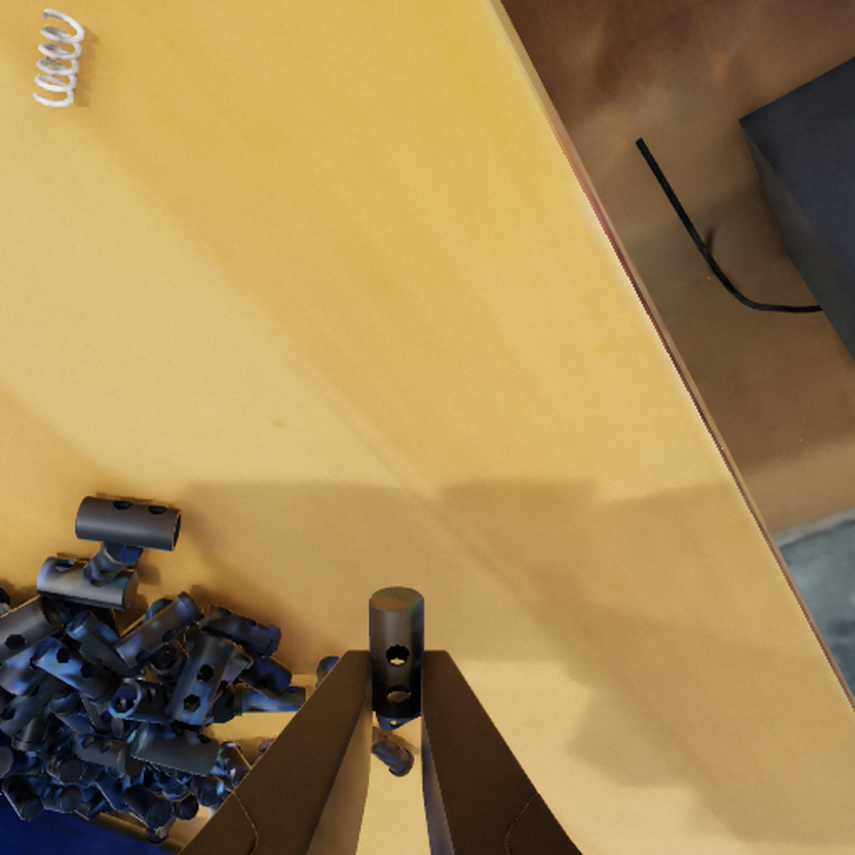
[request] Longest side of the dark grey sleeve at (137, 531) — how long, in cm?
[reply] 1.9
[request] Okay, the dark sleeve at (401, 635) versus the dark grey sleeve at (137, 531): which one's closer to the camera?
[reply] dark sleeve
